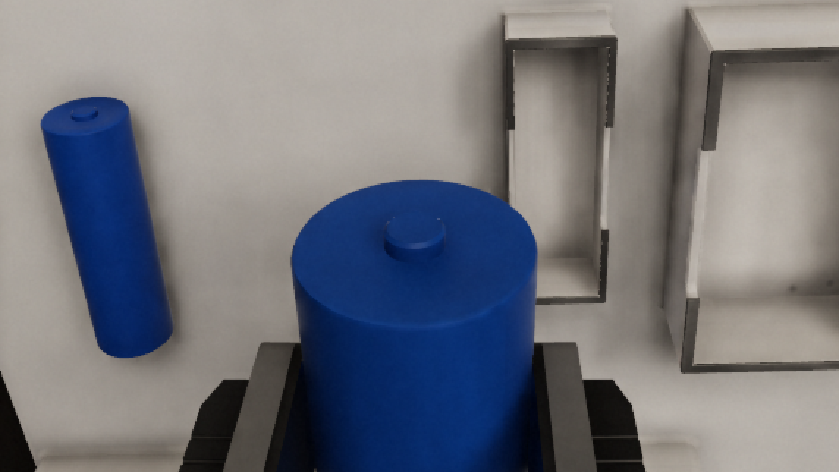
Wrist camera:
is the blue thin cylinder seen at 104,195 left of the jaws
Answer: Yes
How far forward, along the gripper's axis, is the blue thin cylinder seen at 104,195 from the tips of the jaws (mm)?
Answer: 40mm
